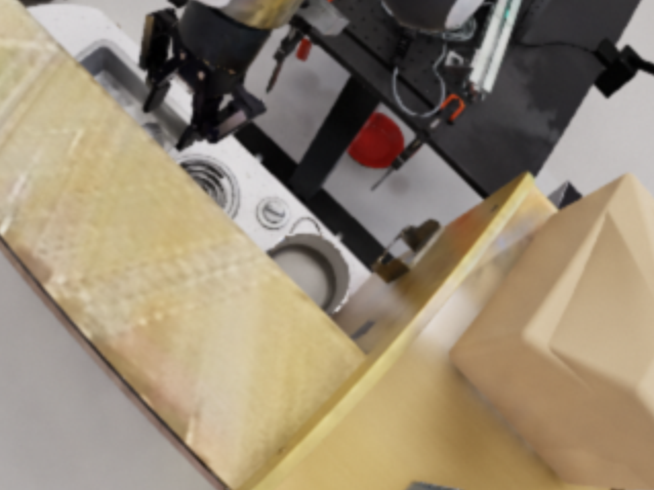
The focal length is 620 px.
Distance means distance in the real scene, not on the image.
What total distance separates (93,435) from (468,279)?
109.9cm

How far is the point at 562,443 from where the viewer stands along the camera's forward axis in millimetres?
457

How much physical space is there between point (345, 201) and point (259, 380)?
1.175 m

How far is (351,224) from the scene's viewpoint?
1583mm

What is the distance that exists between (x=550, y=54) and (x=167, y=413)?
90.8cm

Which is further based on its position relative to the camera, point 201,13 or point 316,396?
point 316,396

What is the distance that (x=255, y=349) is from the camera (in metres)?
0.489

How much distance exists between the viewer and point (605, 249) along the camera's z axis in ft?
1.391

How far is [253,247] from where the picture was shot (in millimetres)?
509

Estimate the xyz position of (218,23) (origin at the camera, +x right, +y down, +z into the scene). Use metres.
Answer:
(-0.081, -0.170, 0.449)

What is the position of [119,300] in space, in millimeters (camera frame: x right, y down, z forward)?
(-161, 46, 469)

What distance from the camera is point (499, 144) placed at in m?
0.949

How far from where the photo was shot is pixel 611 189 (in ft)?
1.526

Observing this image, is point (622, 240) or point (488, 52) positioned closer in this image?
point (622, 240)

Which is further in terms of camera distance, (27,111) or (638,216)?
(27,111)

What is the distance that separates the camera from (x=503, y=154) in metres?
0.946

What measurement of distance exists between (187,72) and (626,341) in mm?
414
